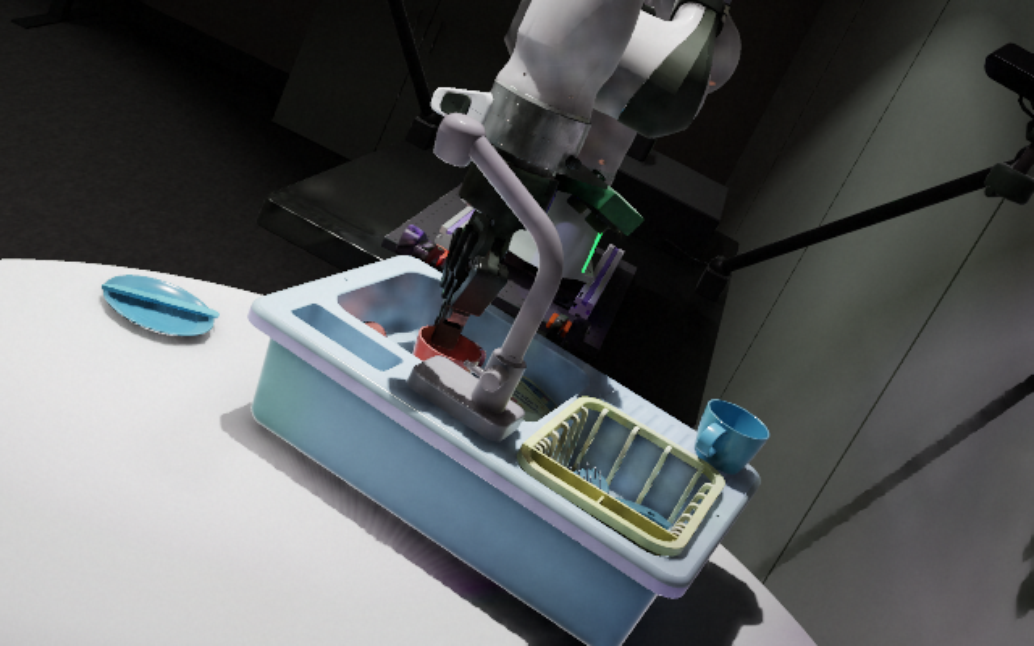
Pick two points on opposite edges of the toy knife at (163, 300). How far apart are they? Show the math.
Physical size: about 10.3 cm
Opposite edges: (101, 284), (219, 315)
Size in pixels = sqrt((219 - 101)^2 + (315 - 284)^2) = 122 px
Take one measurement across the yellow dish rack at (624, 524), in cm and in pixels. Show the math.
Physical size: about 14.0 cm
Opposite edges: (547, 423), (700, 523)
Size in pixels = sqrt((700 - 547)^2 + (523 - 423)^2) = 183 px
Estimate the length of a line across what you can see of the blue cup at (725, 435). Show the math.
Physical size: about 5.3 cm
Opposite edges: (701, 418), (754, 455)
Size in pixels = sqrt((754 - 701)^2 + (455 - 418)^2) = 65 px
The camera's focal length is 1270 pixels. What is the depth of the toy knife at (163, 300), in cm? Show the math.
Depth = focal length * physical size / size in pixels = 1270 * 10.3 / 122 = 107.2 cm
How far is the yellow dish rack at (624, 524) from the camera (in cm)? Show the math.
Depth = focal length * physical size / size in pixels = 1270 * 14.0 / 183 = 97.2 cm
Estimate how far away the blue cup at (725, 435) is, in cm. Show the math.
Depth = focal length * physical size / size in pixels = 1270 * 5.3 / 65 = 103.6 cm
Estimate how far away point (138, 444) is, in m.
0.914
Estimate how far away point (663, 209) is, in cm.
222.4
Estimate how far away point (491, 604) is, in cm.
93.3
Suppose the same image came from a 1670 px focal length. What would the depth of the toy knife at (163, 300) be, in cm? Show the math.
Depth = focal length * physical size / size in pixels = 1670 * 10.3 / 122 = 141.0 cm
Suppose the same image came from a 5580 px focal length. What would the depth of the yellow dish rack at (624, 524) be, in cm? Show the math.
Depth = focal length * physical size / size in pixels = 5580 * 14.0 / 183 = 426.9 cm
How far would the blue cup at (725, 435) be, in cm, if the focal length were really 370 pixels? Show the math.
Depth = focal length * physical size / size in pixels = 370 * 5.3 / 65 = 30.2 cm
